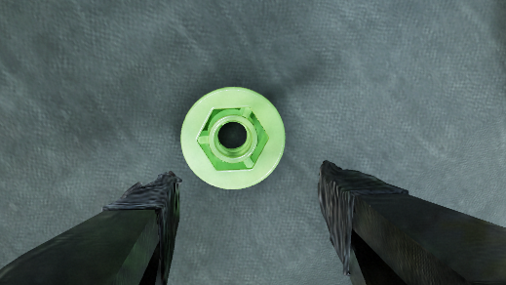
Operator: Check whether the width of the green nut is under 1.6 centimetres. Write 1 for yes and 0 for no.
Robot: 0
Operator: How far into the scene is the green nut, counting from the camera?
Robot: 18.3 centimetres.
